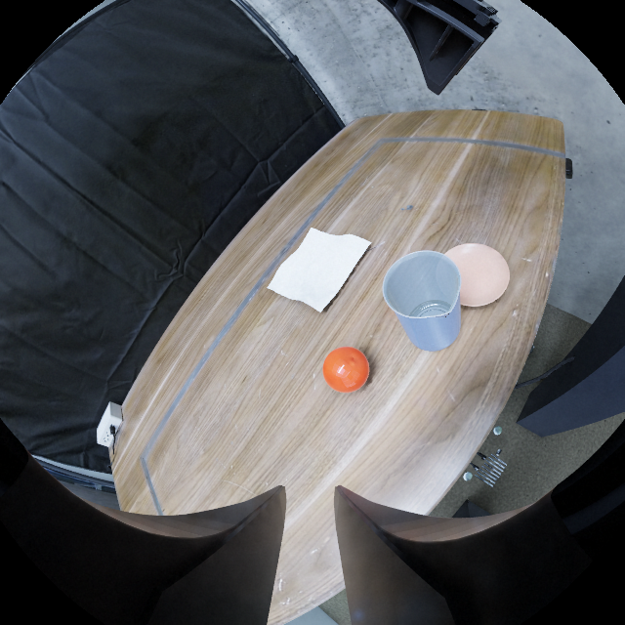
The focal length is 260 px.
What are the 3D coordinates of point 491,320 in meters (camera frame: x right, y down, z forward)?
(0.210, 0.010, 0.252)

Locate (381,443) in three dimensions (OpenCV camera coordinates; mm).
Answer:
(76, 146, 254)

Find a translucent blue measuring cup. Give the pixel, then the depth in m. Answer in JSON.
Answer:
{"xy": [414, 296], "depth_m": 0.291}

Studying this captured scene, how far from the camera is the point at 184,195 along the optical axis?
1.871ft

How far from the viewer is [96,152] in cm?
37.3

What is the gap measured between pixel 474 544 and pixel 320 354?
1.146 feet

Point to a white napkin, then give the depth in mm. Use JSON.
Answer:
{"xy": [317, 286], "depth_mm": 410}

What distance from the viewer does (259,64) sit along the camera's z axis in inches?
21.20

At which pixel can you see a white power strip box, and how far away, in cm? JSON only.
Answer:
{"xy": [106, 421], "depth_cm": 55.1}

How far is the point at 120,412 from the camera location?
1.975 feet

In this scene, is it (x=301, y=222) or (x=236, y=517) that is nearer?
(x=236, y=517)

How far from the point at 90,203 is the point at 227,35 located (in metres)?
0.647

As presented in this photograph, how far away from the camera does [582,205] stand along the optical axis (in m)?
0.423

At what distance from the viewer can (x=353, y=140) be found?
68.1 centimetres

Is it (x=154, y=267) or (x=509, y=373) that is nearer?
(x=509, y=373)

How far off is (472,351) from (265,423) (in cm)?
29.1

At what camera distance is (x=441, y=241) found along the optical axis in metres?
0.342

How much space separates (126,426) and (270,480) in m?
0.564

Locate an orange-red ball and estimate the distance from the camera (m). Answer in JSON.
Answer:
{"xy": [349, 363], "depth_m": 0.270}

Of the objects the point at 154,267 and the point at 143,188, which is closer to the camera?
the point at 143,188

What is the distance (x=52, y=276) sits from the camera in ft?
1.279
